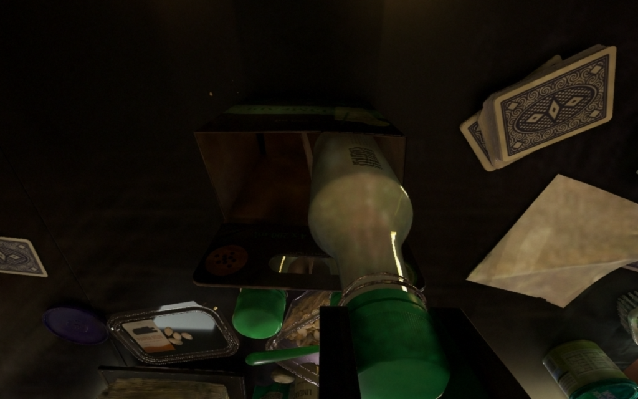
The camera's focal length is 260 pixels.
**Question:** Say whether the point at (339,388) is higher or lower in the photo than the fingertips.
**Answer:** lower

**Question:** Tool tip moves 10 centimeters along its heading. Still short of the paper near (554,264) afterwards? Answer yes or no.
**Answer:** yes

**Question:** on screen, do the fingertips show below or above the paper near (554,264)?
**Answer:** below

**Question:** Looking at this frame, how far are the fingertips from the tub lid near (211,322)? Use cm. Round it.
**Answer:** around 39 centimeters

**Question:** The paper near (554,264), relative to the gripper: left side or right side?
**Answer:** right

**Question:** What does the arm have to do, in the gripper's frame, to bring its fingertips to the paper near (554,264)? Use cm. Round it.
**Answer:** right: 27 centimeters, then down: 11 centimeters, then forward: 23 centimeters

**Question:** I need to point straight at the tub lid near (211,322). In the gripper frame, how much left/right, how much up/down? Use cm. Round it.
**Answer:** left: 18 centimeters, then down: 22 centimeters

